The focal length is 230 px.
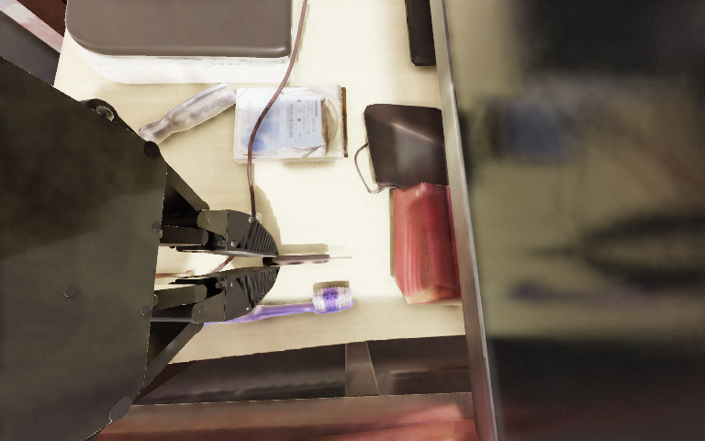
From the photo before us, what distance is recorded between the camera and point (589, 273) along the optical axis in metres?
0.08

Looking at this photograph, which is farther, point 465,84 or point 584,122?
point 465,84

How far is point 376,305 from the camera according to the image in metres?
0.20

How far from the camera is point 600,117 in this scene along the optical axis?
7.4 centimetres

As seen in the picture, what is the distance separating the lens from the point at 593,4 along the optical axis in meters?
0.08

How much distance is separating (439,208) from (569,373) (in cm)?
11.5

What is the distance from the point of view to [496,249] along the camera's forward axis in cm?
12.1

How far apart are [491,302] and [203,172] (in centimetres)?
24.6

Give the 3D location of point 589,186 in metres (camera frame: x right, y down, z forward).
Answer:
(0.079, -0.011, 0.077)

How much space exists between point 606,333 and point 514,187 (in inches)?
2.46

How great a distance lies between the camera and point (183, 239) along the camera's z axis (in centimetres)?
9.5

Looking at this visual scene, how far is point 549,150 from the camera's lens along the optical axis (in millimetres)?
91

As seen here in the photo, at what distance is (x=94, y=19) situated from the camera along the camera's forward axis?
195 mm

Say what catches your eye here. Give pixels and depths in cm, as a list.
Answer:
- dark brown cable (248, 170): 19.9 cm
- purple toothbrush (342, 300): 18.0 cm
- small dark screwdriver (324, 257): 17.8 cm

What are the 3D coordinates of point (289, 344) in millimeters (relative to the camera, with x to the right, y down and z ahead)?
(-51, 101, 189)

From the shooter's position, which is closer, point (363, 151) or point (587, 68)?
point (587, 68)

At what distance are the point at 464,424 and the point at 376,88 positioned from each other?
0.28 metres

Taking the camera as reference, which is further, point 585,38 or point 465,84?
point 465,84
